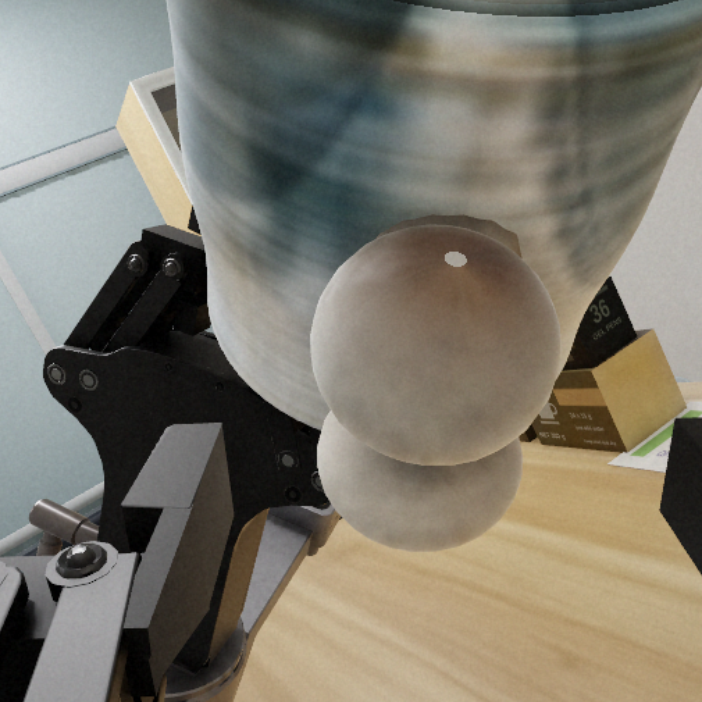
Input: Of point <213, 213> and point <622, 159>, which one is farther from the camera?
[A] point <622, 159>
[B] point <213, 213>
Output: B
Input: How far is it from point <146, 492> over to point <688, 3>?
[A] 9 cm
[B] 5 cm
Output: A
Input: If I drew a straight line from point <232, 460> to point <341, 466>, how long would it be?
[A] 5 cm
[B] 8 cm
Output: B
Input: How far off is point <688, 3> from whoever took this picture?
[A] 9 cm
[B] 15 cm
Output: A
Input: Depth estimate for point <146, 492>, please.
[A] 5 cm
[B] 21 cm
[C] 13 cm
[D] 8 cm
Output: D
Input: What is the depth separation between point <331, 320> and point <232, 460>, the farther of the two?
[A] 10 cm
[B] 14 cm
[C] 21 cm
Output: A
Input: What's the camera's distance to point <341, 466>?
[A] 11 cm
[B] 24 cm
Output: A
